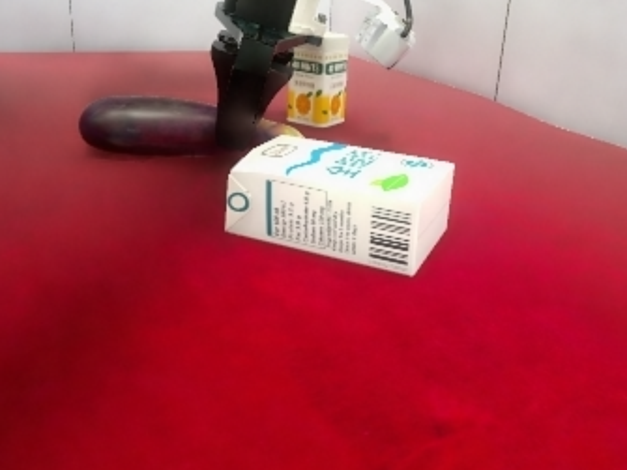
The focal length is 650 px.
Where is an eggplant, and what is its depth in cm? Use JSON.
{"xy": [102, 126], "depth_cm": 44.4}
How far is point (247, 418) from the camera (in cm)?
21.3
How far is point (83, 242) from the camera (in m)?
0.328
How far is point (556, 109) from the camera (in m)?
0.709
